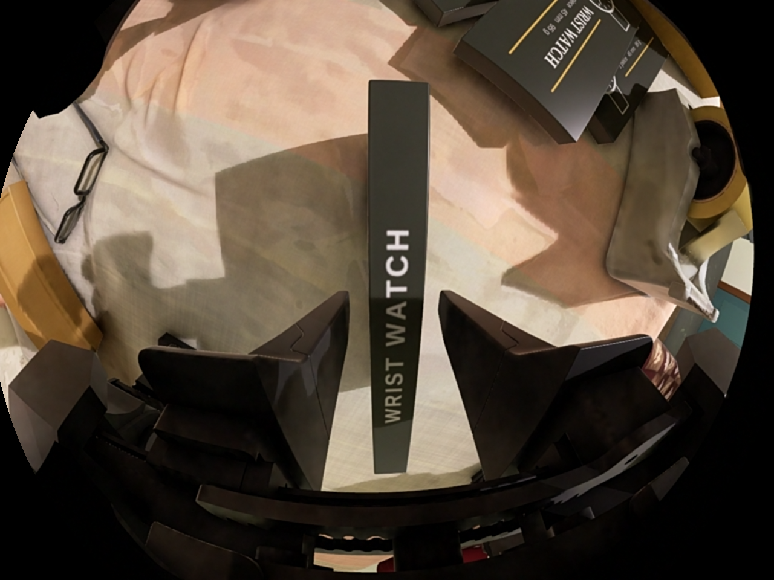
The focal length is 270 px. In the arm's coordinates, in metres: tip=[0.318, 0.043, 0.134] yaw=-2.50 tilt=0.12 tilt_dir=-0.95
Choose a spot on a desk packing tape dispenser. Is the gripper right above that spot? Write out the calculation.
Desk packing tape dispenser: pixel (647, 233)
Going straight down, the gripper lands at: (385, 254)
Offset right in the picture ≈ 0.214 m
Offset up in the picture ≈ 0.036 m
Picture right, in the arm's axes = (cos(yaw), sin(yaw)) = (cos(-2.50), sin(-2.50)) = (-0.801, -0.598)
Picture up, in the arm's axes = (-sin(yaw), cos(yaw)) = (0.598, -0.801)
Move = offset right · picture right + offset up · picture up = 0.214 · (-0.801, -0.598) + 0.036 · (0.598, -0.801) = (-0.150, -0.157) m
Target = tip + move = (0.318, 0.043) + (-0.150, -0.157) = (0.168, -0.114) m
Length of the move = √((-0.150)² + (-0.157)²) = 0.217 m
Lined up (within 0.02 m)? 0.217 ≥ 0.02, so no
